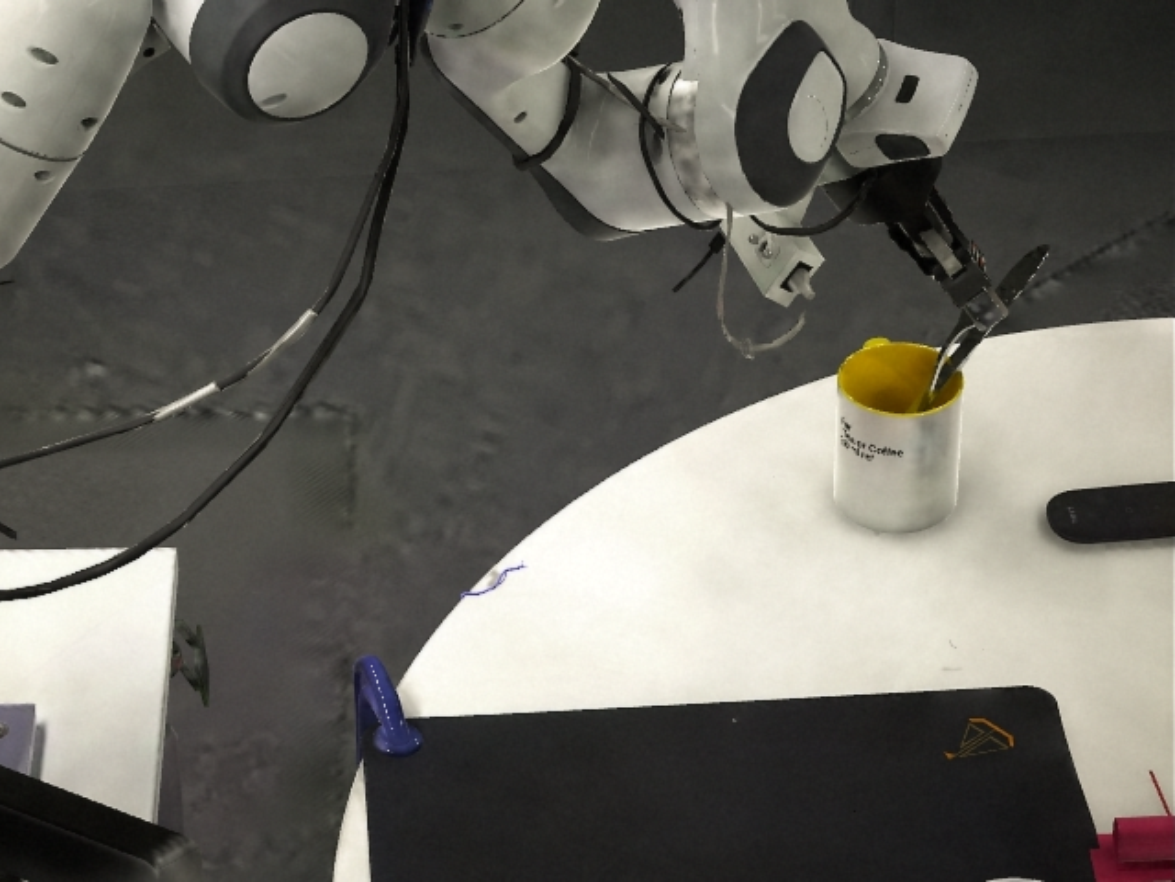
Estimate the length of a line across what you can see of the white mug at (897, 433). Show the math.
True size: about 12.5 cm
Edge pixels: (893, 532), (902, 342)
Size in the image = sqrt((902 - 893)^2 + (532 - 342)^2) = 190 px
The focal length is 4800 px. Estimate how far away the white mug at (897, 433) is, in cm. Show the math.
Depth = focal length * true size / size in the image = 4800 * 12.5 / 190 = 315.8 cm
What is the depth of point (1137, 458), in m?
3.18
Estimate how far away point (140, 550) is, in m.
2.59
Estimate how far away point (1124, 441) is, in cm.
319.8
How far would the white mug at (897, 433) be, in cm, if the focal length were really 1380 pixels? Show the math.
Depth = focal length * true size / size in the image = 1380 * 12.5 / 190 = 90.8 cm
